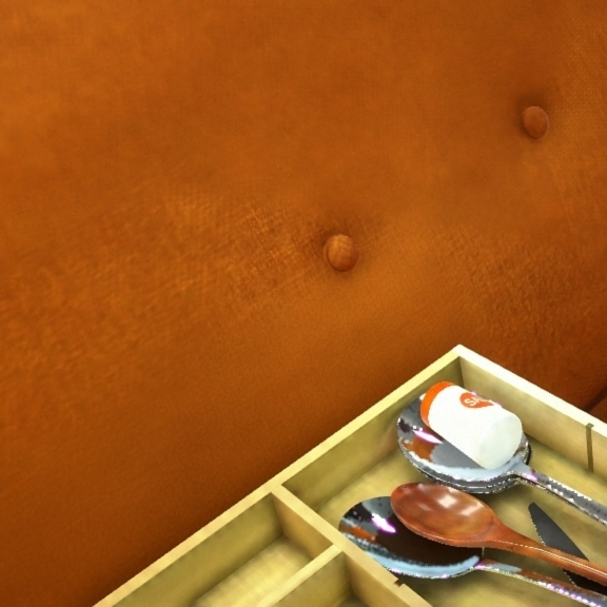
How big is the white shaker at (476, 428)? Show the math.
Physical size ≈ 6.1 cm
Edge pixels: (421, 402), (517, 449)
Size in the image = sqrt((517 - 421)^2 + (449 - 402)^2) = 107 px
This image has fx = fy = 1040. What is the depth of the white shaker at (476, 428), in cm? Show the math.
Depth = focal length * physical size / size in the image = 1040 * 6.1 / 107 = 59.3 cm
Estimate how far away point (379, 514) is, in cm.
57.6
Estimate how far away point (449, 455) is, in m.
0.598
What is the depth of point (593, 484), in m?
0.581
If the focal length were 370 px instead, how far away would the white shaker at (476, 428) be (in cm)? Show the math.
Depth = focal length * physical size / size in the image = 370 * 6.1 / 107 = 21.1 cm
